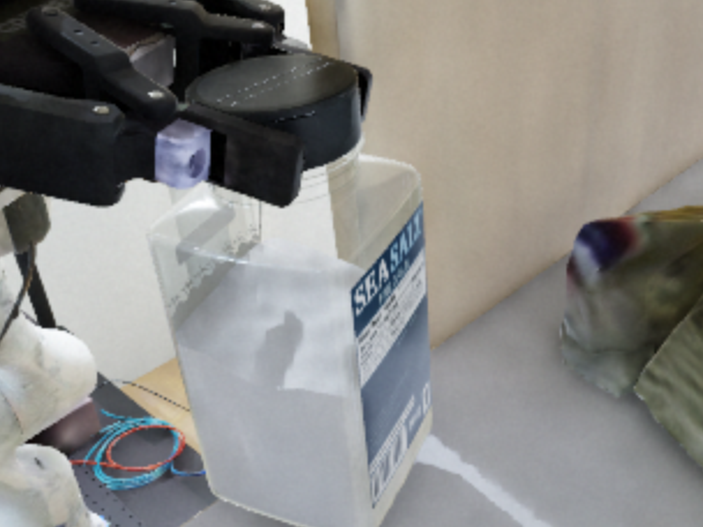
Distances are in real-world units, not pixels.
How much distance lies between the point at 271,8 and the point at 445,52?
0.091 m

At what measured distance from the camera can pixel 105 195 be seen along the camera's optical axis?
23.0cm

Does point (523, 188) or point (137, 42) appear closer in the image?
point (137, 42)

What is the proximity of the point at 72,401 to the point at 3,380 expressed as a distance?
0.091m

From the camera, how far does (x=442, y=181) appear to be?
0.389 m

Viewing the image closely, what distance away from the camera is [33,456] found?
1.052 meters

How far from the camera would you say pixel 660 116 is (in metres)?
0.525

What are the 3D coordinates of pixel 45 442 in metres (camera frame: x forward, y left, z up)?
(1.470, 0.548, -0.321)

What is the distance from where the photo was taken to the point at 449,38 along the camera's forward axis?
1.181 ft

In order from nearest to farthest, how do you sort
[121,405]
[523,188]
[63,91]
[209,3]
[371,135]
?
1. [63,91]
2. [209,3]
3. [371,135]
4. [523,188]
5. [121,405]

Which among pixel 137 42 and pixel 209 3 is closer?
pixel 137 42

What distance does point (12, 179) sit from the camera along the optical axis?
0.231 m

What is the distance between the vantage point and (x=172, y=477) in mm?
1436

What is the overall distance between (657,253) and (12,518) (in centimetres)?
92.1

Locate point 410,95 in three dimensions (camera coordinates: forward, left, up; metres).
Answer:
(0.354, -0.026, 0.073)

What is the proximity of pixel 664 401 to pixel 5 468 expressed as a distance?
33.39 inches

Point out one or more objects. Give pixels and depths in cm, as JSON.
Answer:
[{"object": "salt", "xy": [294, 440], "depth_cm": 28.6}]

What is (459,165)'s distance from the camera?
1.293 feet
